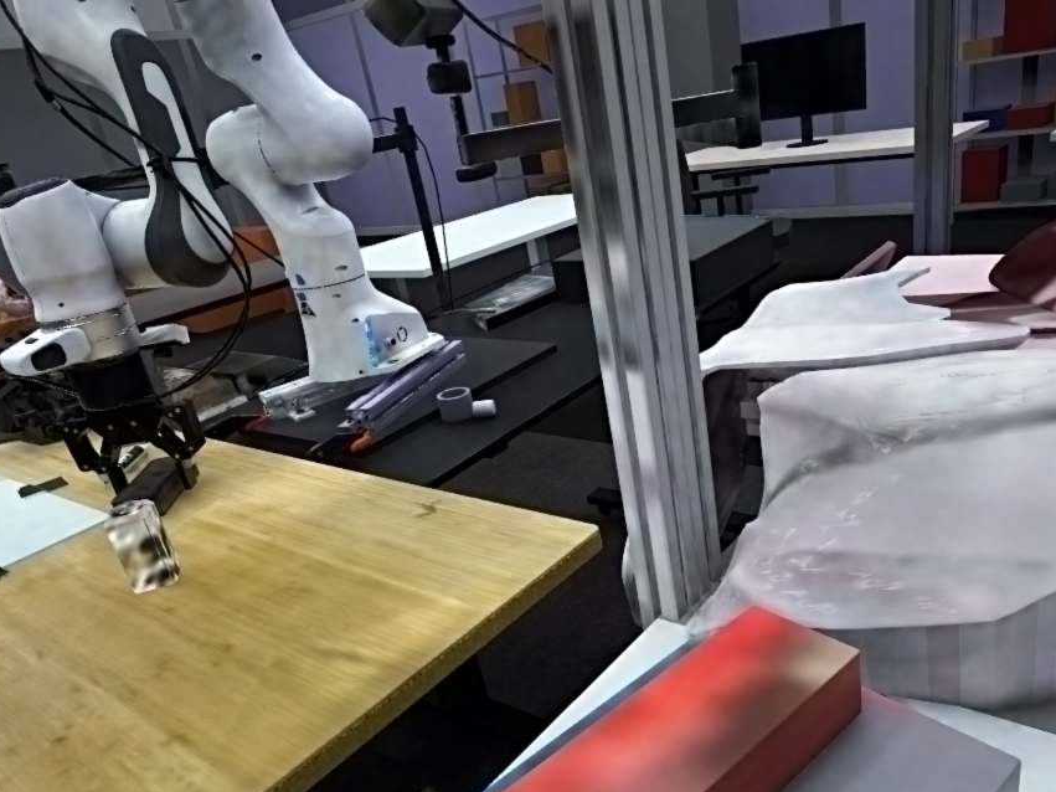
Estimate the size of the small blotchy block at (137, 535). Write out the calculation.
Real size: about 8.6 cm
Edges: (123, 502), (160, 587)
Size in pixels = sqrt((160 - 123)^2 + (587 - 502)^2) = 93 px
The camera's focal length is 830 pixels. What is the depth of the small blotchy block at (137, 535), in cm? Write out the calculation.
Distance = focal length * real size / size in pixels = 830 * 8.6 / 93 = 76.8 cm
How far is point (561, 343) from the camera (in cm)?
151.3
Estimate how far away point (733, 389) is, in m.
0.92
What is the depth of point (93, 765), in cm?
56.6
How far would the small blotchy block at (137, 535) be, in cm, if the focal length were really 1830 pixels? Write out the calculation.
Distance = focal length * real size / size in pixels = 1830 * 8.6 / 93 = 169.2 cm
